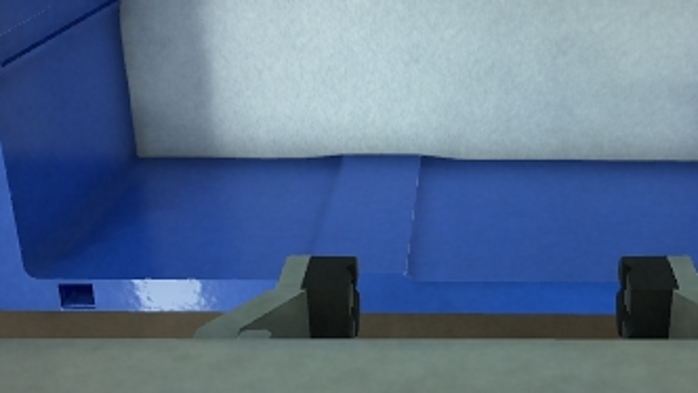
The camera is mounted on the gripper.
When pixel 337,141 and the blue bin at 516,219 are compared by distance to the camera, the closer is the blue bin at 516,219.
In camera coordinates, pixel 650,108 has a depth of 41.5 cm.
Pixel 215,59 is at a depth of 42.9 cm.
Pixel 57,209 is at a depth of 37.7 cm.
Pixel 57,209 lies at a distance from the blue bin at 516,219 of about 16.7 cm.
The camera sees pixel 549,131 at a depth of 42.4 cm.
